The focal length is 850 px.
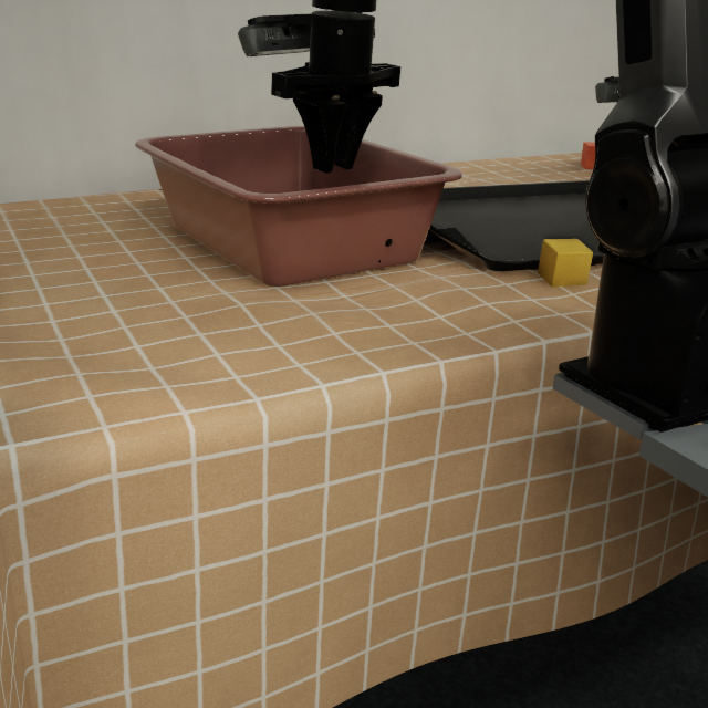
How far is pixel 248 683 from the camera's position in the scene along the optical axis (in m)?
0.598

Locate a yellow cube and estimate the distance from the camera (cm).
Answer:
[574, 268], 76.5 cm

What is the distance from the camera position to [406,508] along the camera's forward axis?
0.636m

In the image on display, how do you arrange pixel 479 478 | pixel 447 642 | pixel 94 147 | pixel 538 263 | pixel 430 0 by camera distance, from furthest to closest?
pixel 430 0 > pixel 94 147 > pixel 538 263 > pixel 447 642 > pixel 479 478

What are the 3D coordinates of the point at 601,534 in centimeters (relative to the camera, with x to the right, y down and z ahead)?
(21.8, 15.9, 75.2)

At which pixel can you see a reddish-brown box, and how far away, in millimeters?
(240,201), 723 millimeters

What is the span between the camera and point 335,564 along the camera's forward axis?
0.614m

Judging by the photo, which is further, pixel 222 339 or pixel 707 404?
pixel 222 339

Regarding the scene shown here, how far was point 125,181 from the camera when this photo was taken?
1.049 meters

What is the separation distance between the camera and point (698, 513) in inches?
33.12

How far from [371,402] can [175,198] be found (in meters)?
0.400

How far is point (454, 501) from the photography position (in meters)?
0.660

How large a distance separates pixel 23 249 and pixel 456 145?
0.684m

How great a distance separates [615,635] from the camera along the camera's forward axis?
143.7 centimetres

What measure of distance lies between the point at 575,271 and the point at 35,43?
63.7 cm

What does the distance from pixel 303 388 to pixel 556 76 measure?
0.953 m

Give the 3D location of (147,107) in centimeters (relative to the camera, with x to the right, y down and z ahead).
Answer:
(-24.9, -29.7, 103.0)

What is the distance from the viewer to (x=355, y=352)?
0.628 meters

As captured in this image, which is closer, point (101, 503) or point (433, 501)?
point (101, 503)
